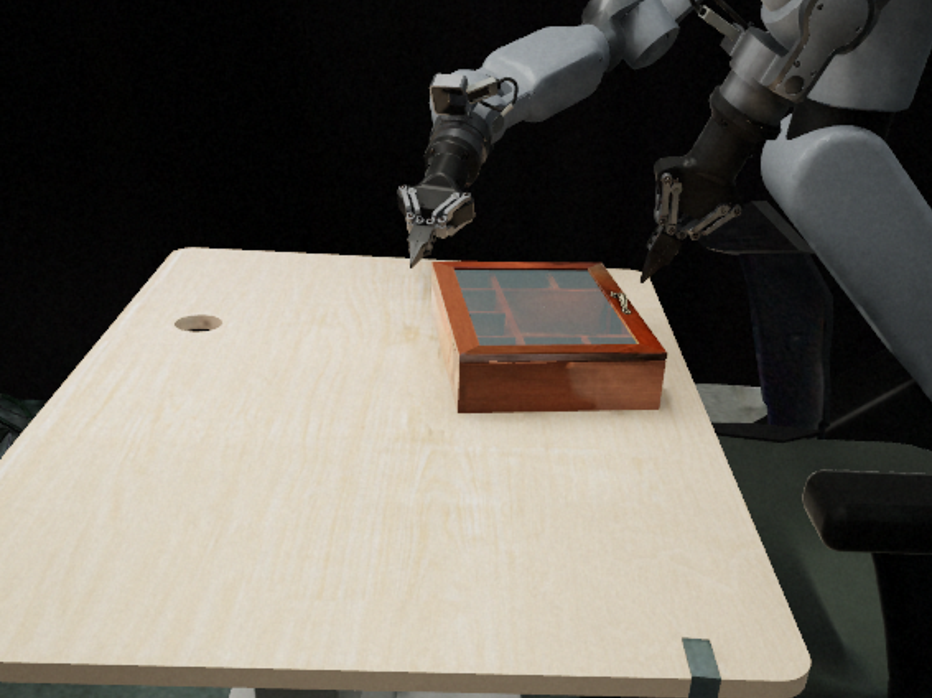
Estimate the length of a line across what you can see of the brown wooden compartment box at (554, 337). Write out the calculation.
Physical span ≈ 22.0 cm
Opposite edges: (438, 337), (654, 337)
Span in pixels = 654 - 438 = 216 px
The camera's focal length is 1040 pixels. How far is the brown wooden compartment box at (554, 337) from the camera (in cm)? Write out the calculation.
Distance from the camera = focal length × physical span / span in pixels = 1040 × 22.0 / 216 = 105.9 cm
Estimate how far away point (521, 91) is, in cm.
133.5
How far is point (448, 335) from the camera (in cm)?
100.1
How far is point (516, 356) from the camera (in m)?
0.93
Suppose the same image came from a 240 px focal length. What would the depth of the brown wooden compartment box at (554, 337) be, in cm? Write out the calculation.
Distance from the camera = focal length × physical span / span in pixels = 240 × 22.0 / 216 = 24.4 cm
